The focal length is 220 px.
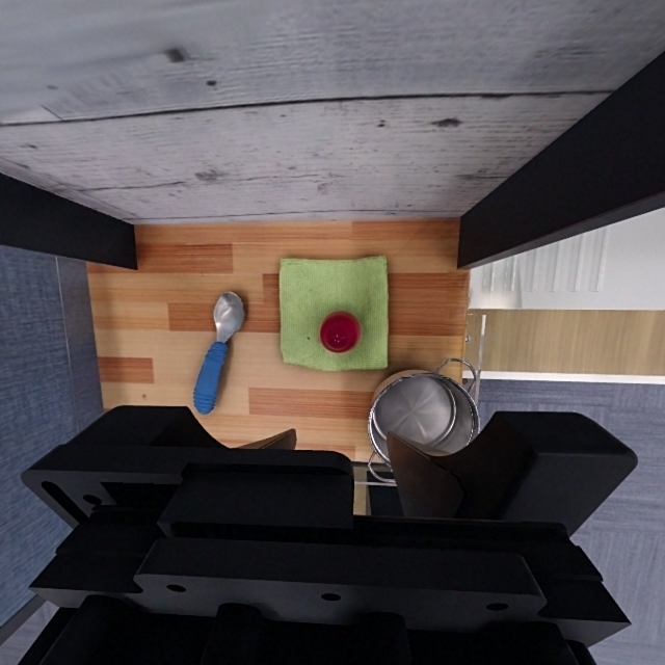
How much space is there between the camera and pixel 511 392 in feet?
2.638

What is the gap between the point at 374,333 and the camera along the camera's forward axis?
208mm

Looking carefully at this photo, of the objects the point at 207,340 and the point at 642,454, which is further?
the point at 642,454

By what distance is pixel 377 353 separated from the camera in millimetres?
209

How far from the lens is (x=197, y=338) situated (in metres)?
0.233

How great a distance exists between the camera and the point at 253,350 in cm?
23.1

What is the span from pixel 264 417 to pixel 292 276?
15.4 centimetres

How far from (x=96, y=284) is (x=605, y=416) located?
141.6cm

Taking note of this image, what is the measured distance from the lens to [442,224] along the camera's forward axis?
20.3 centimetres

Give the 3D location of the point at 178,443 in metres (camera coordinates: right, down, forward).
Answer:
(-0.036, 0.026, 0.050)

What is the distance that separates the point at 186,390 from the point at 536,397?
42.86 inches

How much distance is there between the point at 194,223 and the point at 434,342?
0.887 feet

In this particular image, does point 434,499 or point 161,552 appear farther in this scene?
point 434,499

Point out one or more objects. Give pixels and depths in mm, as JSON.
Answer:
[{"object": "spoon", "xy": [232, 315], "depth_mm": 226}, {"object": "dark red rounded cone", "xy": [339, 324], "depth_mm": 176}, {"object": "white cabinet", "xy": [517, 376], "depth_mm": 328}]

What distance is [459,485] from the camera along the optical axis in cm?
6.2

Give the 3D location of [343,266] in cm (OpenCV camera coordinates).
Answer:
(1.0, -6.3, 20.6)

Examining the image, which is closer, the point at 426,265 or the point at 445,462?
the point at 445,462

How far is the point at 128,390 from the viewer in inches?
9.71
